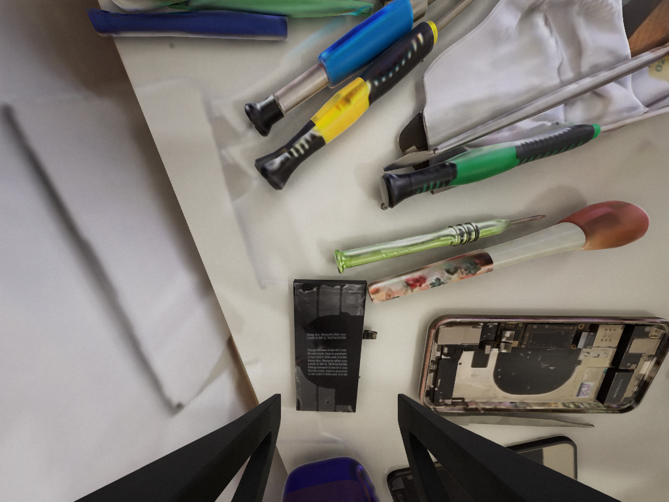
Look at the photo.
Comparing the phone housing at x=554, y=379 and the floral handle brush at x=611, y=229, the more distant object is the phone housing.
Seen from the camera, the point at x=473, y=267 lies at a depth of 10.1 cm.
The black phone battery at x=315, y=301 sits 11.8 cm from the camera.
